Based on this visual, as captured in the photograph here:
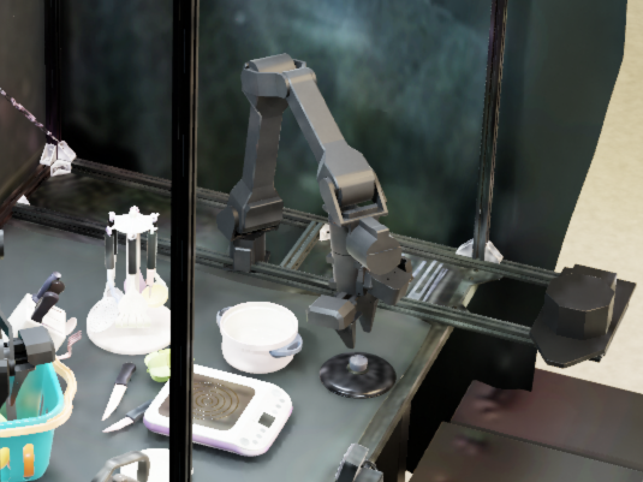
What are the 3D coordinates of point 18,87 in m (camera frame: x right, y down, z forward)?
(-0.488, -0.248, 3.774)

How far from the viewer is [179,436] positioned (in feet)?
8.283

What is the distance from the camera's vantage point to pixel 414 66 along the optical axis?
361.5 cm

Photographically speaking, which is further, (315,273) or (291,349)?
(315,273)

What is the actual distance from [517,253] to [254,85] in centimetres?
57.0

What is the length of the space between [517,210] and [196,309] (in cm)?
53.3

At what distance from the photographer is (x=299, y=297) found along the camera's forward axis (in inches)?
143.15

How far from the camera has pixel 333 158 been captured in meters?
3.309

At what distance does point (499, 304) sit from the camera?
12.486 feet

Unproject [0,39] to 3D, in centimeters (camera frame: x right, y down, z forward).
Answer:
(-50.3, -31.6, 366.9)

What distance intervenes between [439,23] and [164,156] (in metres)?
0.602

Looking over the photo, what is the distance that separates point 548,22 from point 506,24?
6.3 centimetres

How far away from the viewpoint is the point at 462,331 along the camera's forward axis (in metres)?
3.868

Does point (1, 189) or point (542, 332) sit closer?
point (542, 332)

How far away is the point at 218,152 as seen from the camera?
12.728ft

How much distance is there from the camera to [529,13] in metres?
3.520

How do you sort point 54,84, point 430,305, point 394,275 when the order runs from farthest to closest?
point 54,84 → point 430,305 → point 394,275
